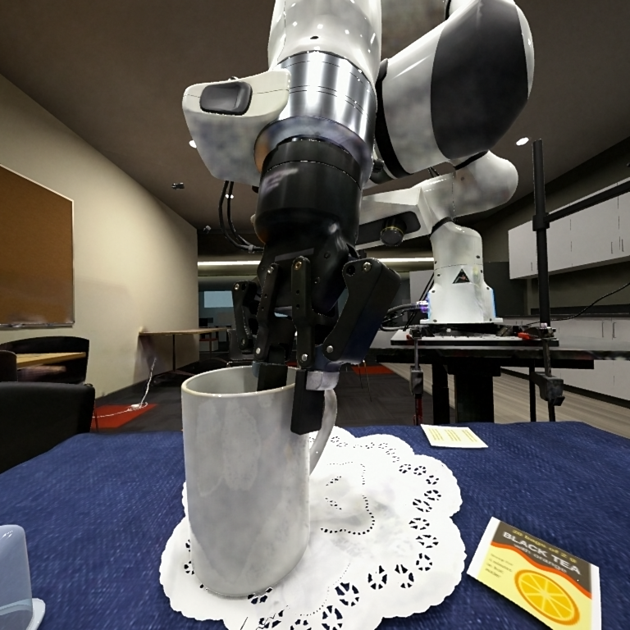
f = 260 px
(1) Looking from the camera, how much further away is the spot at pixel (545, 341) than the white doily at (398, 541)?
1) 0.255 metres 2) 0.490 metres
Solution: 1) 0.255 metres
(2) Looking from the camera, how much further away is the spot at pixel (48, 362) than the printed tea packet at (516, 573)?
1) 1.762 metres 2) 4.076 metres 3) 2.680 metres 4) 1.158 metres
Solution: 4) 1.158 metres
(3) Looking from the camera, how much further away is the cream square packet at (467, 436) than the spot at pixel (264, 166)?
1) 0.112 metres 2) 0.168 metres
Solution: 2) 0.168 metres
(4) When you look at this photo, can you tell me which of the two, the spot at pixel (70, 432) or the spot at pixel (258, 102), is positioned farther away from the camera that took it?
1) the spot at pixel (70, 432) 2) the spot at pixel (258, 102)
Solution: 1) the spot at pixel (70, 432)
